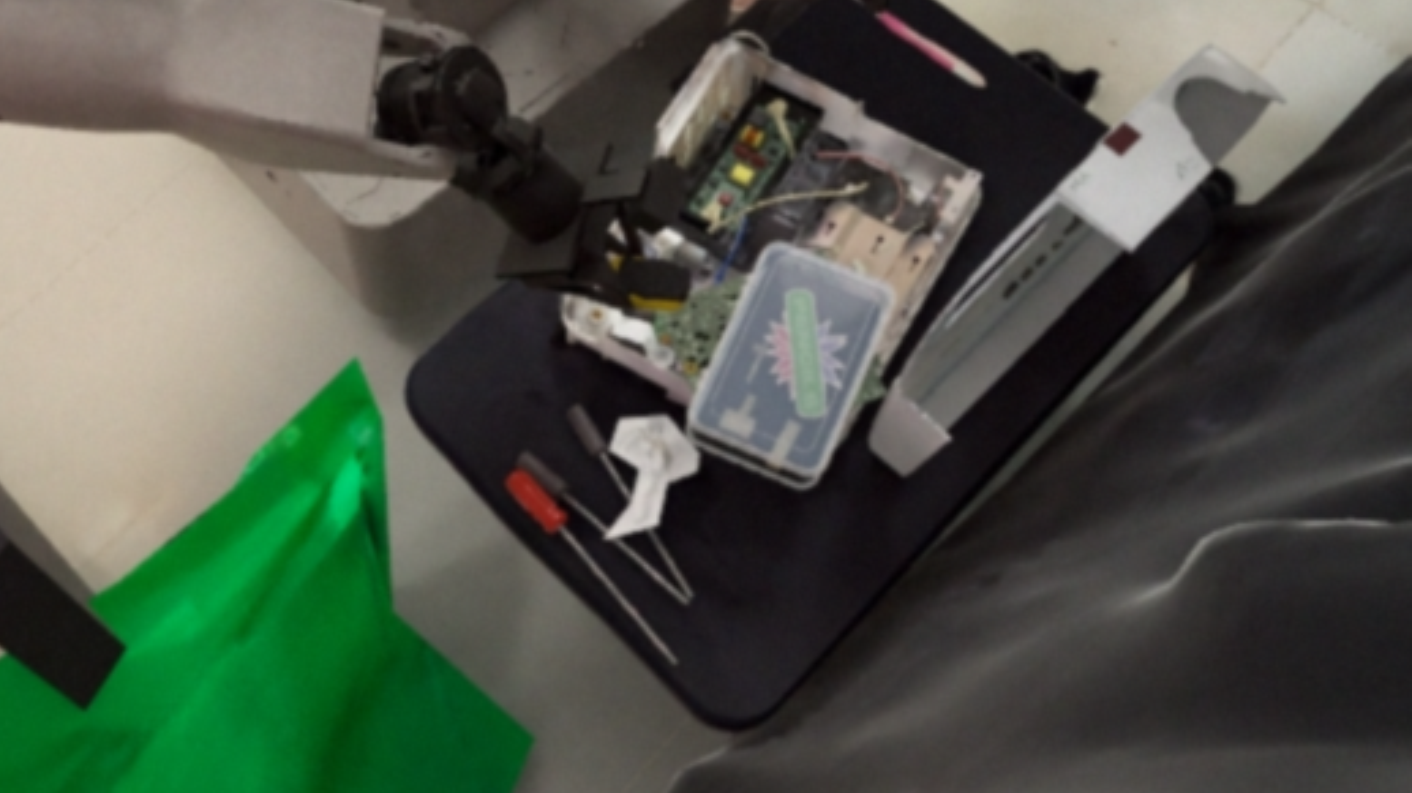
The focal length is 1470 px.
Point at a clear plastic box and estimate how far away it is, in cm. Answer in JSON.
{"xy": [764, 393], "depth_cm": 107.6}
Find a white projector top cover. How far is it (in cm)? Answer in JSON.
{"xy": [1124, 189], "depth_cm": 99.2}
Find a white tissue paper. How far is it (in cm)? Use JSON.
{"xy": [628, 442], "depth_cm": 119.8}
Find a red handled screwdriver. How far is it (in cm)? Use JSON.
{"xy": [527, 491], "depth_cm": 116.9}
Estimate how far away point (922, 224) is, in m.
1.197
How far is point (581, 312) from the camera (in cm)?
124.8
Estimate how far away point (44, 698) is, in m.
1.209
